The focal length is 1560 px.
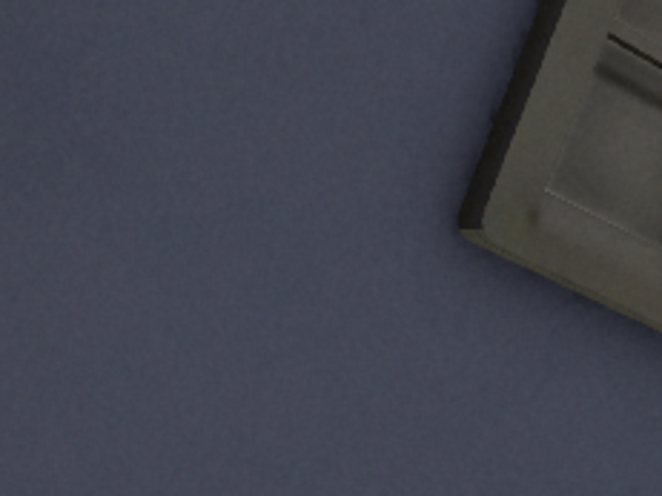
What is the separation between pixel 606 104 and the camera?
23.9 cm

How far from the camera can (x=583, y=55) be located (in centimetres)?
23.4

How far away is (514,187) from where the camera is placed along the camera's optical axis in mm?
231

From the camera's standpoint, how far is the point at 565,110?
0.233 meters

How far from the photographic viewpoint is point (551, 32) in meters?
0.232

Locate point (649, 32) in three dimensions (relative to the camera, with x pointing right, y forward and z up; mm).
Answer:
(50, 242, 34)

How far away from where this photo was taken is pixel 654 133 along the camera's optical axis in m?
0.243

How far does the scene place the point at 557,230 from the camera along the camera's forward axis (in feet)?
0.767

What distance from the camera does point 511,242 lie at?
0.231m

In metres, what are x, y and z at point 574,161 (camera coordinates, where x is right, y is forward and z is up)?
(0.037, 0.238, 0.013)

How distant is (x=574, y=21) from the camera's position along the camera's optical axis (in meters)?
0.233
